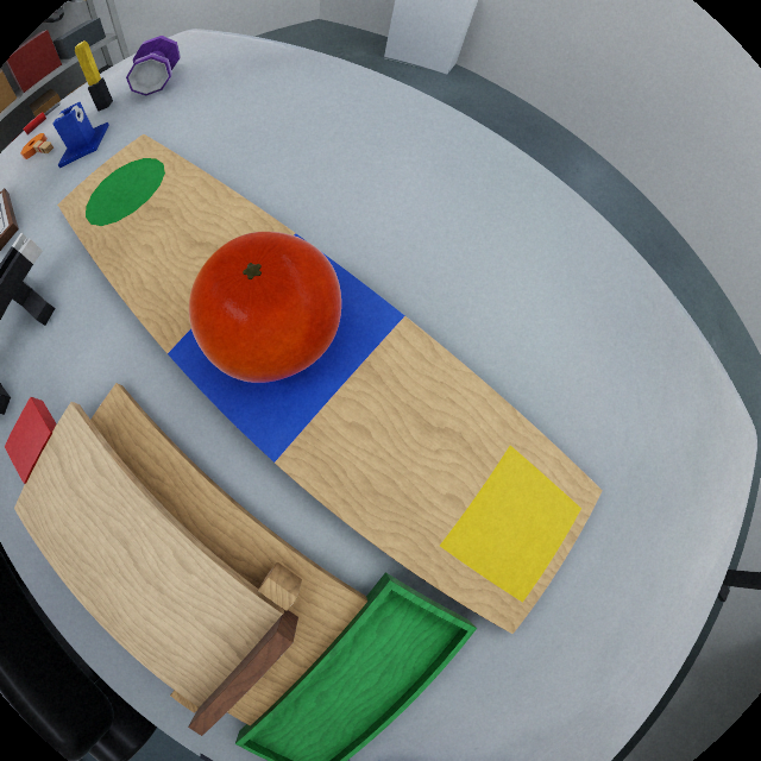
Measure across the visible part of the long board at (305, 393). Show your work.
Real size ≈ 11.0 cm
Endpoints: (260, 449), (383, 298)
Size in the image = sqrt((383 - 260)^2 + (449 - 298)^2) = 195 px
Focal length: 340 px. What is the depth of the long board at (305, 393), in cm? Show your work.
Distance = focal length * real size / size in the image = 340 * 11.0 / 195 = 19.2 cm
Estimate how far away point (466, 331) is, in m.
0.21
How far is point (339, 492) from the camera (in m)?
0.17
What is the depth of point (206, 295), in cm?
12.3
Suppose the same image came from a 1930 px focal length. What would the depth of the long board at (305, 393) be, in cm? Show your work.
Distance = focal length * real size / size in the image = 1930 * 11.0 / 195 = 108.9 cm
